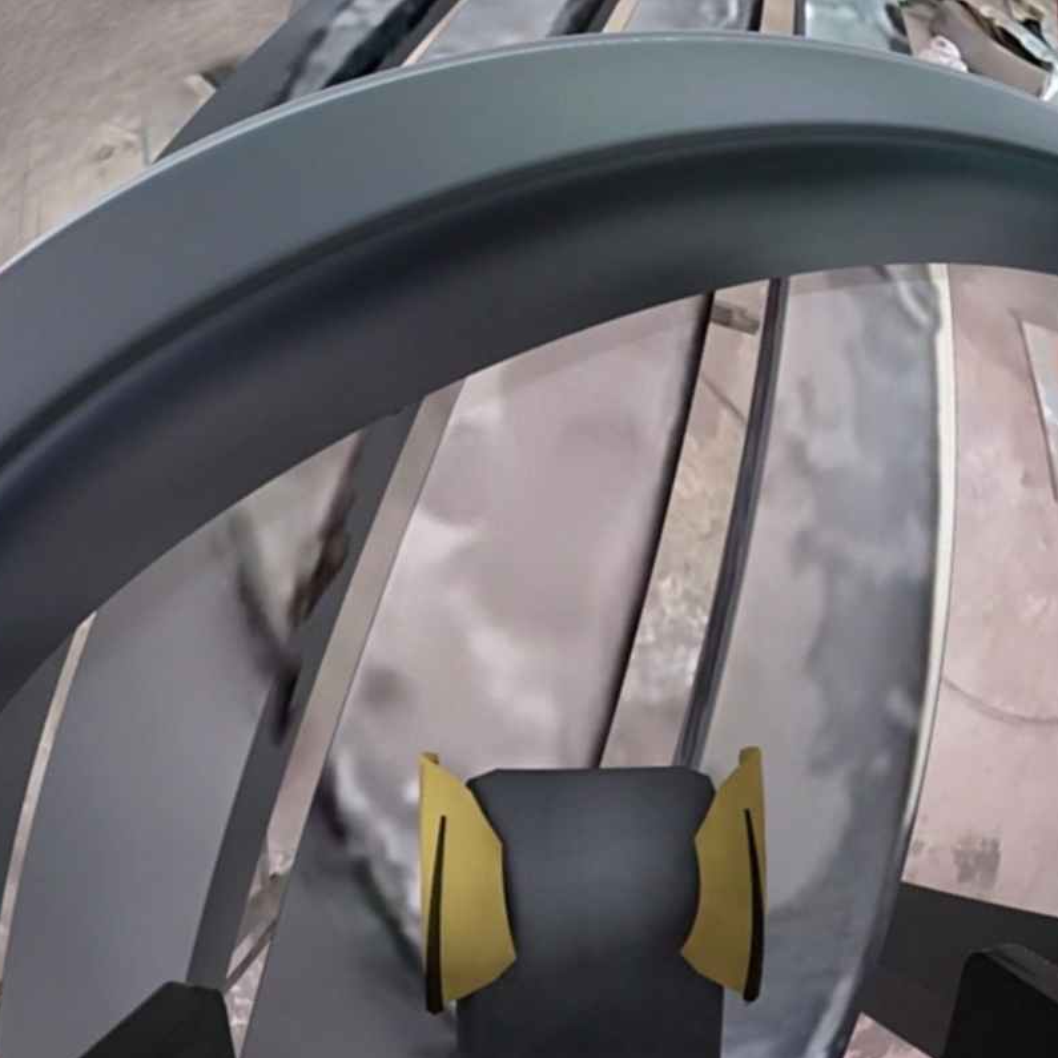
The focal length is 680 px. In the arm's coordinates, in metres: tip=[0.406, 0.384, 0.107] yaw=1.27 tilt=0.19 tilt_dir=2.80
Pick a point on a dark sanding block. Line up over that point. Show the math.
Dark sanding block: at (590, 1006)
Where the gripper would land: (581, 957)
Gap right in the image ≈ 0.001 m
Gap up in the image ≈ -0.010 m
Image right, in the arm's axes = (cos(yaw), sin(yaw)) = (cos(1.27), sin(1.27)) = (0.296, 0.955)
Image up, in the arm's axes = (-sin(yaw), cos(yaw)) = (-0.955, 0.296)
Move = gap right * image right + gap up * image up = 0.001 * (0.296, 0.955) + (-0.010) * (-0.955, 0.296) = (0.010, -0.002) m
Target = tip + move = (0.406, 0.384) + (0.010, -0.002) = (0.416, 0.382) m
Distance to move = sqrt(0.010^2 + (-0.002)^2) = 0.010 m
Lined up to begin with (within 0.02 m)? 0.010 < 0.02, so yes
